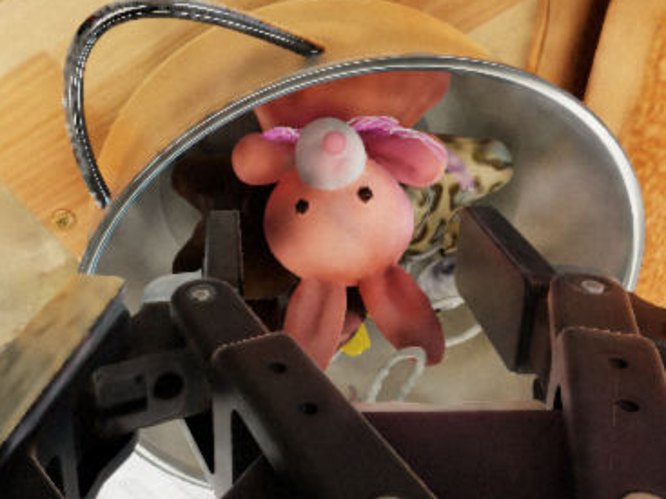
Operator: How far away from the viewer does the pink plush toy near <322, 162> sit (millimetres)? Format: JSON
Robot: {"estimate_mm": 152}
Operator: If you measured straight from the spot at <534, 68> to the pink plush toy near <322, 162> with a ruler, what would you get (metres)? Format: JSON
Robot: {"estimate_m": 0.087}
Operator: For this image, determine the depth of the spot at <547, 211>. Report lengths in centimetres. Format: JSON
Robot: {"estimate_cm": 20.2}
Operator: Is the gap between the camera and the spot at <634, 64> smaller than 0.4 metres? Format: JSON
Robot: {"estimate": true}
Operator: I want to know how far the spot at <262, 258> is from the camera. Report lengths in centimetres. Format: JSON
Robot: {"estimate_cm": 17.6}
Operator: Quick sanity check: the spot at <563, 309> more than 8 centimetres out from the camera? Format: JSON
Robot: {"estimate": true}
